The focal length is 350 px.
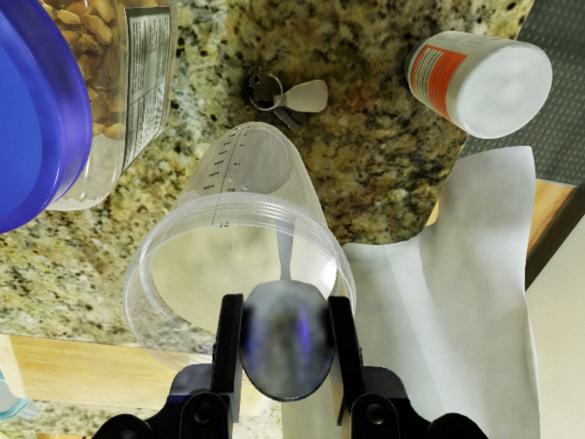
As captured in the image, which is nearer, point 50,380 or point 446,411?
point 446,411

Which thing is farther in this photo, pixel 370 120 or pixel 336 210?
pixel 336 210

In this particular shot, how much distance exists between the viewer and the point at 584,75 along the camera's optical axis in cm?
124.9

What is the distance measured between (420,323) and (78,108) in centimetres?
28.0

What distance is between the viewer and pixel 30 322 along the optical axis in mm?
408

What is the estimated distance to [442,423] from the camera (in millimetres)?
89

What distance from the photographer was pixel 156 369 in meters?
0.605

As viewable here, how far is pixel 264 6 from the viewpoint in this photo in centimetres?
25.5

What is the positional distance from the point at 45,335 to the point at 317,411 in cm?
36.4

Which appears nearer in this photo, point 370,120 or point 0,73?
point 0,73

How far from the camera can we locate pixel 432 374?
254 mm

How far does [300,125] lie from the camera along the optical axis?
11.89 inches

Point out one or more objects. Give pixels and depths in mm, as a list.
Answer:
- metal spoon (290, 372): 100 mm
- white bottle (516, 87): 193 mm

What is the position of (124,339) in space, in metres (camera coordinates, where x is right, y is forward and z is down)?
(-0.211, 0.431, 0.150)

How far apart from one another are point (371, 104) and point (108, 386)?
654 mm

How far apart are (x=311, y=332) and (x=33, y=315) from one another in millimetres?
432

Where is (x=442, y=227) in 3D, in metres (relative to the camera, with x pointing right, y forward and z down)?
(0.150, 0.355, 0.008)

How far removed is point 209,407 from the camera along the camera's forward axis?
0.090 metres
